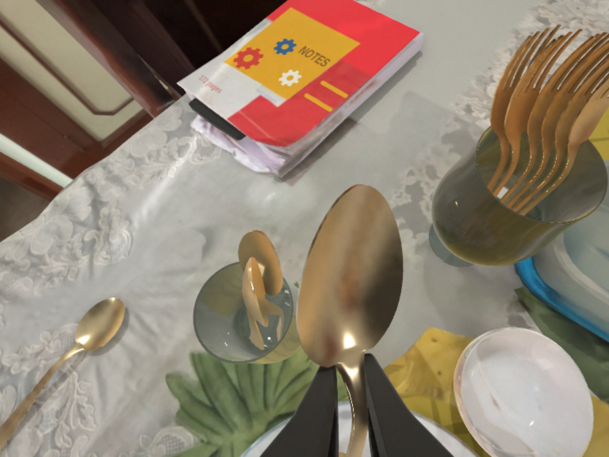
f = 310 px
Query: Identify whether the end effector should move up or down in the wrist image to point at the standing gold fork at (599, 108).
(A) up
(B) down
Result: A
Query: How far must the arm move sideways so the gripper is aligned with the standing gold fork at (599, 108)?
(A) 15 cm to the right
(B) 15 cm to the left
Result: A
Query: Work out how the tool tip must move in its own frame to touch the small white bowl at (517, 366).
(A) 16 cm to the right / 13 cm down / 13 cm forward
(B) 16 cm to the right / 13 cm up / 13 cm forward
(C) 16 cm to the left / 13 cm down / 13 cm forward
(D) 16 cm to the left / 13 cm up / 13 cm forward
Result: A
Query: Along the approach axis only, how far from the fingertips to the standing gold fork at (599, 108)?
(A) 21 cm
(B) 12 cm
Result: B
